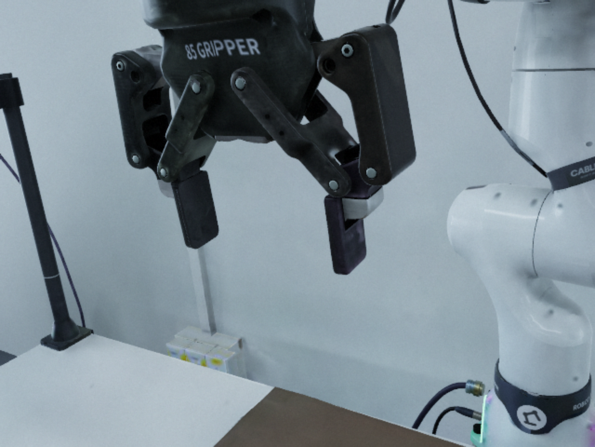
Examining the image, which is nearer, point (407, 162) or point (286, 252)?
point (407, 162)

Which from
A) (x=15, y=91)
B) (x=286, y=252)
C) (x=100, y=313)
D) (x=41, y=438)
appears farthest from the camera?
(x=100, y=313)

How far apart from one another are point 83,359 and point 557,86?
2.757 feet

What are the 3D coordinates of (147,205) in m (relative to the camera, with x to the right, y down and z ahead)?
(-0.458, -0.055, 1.787)

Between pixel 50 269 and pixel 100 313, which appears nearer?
pixel 50 269

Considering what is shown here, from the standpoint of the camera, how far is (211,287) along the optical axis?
1.751 meters

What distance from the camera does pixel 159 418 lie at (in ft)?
2.727

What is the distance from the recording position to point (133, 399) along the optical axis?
34.75 inches

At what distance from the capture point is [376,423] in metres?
0.775

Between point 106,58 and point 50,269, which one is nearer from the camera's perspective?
point 50,269

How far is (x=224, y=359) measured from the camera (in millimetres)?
1648

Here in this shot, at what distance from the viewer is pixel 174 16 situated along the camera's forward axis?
0.730 ft

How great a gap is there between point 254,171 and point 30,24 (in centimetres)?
90.6

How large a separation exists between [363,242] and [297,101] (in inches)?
2.87

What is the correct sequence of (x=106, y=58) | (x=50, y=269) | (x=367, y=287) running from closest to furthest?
(x=50, y=269) < (x=367, y=287) < (x=106, y=58)

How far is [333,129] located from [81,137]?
1.760 m

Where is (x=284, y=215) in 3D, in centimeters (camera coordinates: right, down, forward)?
(-3.2, -2.0, 151.3)

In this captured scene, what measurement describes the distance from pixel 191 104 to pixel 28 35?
72.30 inches

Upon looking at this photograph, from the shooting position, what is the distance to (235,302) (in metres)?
1.716

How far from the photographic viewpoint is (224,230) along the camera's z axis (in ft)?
5.401

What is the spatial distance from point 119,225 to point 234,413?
1.202 m

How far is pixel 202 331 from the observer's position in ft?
5.907

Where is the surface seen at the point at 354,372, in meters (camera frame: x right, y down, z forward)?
(0.152, 0.394, 1.557)
